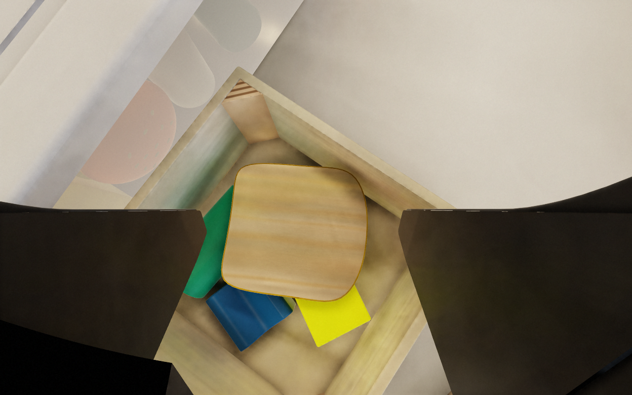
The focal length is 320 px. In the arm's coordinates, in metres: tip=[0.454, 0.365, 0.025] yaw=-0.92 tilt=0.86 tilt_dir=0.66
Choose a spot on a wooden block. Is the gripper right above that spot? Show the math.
Wooden block: pixel (313, 215)
Spot straight below the gripper: (306, 225)
Offset right in the image ≈ 0.004 m
Offset up in the image ≈ 0.006 m
Image right, in the arm's axes = (cos(yaw), sin(yaw)) = (cos(-0.92), sin(-0.92)) = (0.606, -0.796)
Image up, in the arm's axes = (-sin(yaw), cos(yaw)) = (0.796, 0.606)
Move = offset right · image right + offset up · image up = 0.004 · (0.606, -0.796) + 0.006 · (0.796, 0.606) = (0.007, 0.000) m
Goal = tip + move = (0.454, 0.365) + (0.007, 0.000) = (0.461, 0.365) m
Length of the move = √(0.007² + 0.000²) = 0.007 m
Lined up (within 0.02 m)? 0.007 < 0.02, so yes
